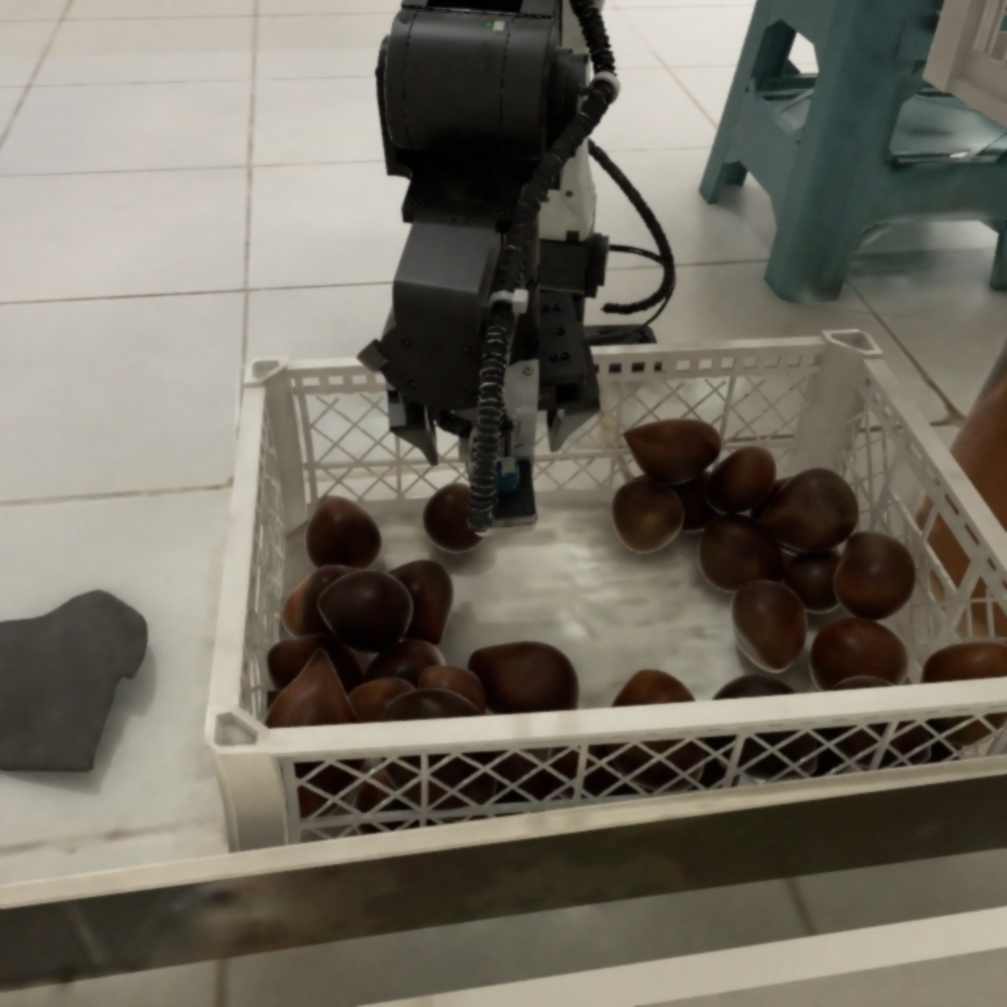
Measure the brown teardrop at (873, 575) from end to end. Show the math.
Real size ≈ 4.5 cm
Edge pixels: (838, 566), (914, 587)
Size in the image = √((914 - 838)² + (587 - 566)²) = 79 px
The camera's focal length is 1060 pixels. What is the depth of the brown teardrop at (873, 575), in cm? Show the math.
Depth = focal length × real size / size in the image = 1060 × 4.5 / 79 = 60.4 cm
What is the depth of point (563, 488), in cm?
77.4
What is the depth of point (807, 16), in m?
0.98
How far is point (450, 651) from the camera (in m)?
0.67
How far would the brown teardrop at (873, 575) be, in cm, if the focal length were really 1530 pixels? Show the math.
Depth = focal length × real size / size in the image = 1530 × 4.5 / 79 = 87.2 cm
